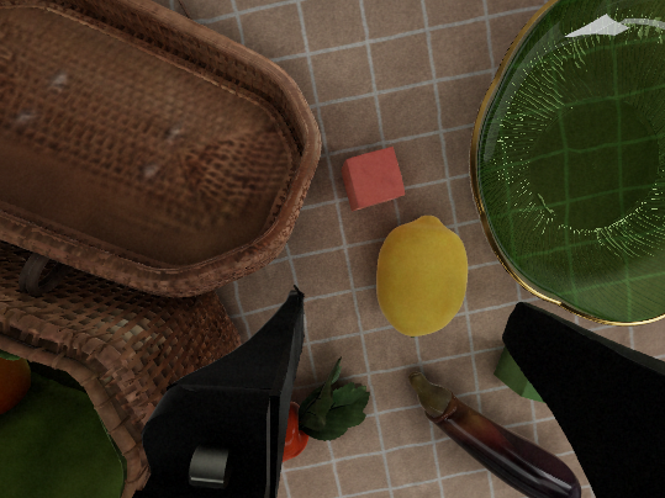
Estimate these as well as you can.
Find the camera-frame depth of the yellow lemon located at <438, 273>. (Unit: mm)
about 179 mm

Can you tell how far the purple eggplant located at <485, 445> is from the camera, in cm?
about 21.8 cm

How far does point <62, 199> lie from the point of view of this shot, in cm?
about 15.0 cm

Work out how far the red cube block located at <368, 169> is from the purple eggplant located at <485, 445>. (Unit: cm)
about 23.4 cm

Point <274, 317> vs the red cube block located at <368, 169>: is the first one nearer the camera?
yes

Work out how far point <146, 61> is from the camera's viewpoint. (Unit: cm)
about 19.5 cm

